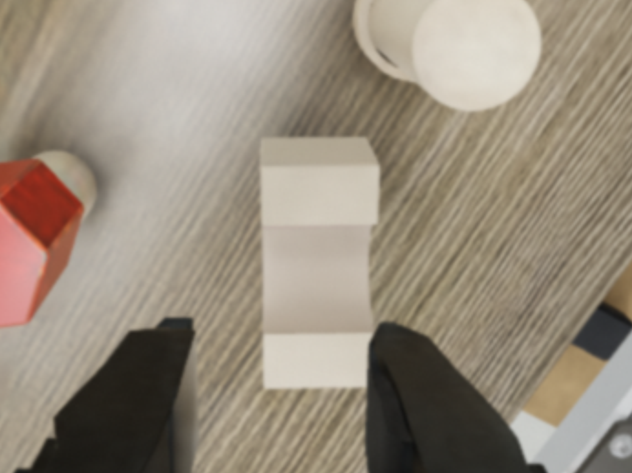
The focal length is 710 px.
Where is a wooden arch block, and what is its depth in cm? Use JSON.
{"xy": [305, 205], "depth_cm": 17.4}
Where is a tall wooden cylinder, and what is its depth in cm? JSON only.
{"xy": [490, 33], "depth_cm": 15.9}
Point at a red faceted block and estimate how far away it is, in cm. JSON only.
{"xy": [24, 210], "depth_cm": 19.8}
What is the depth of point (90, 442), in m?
0.098
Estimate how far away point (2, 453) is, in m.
0.292
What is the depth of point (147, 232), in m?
0.267
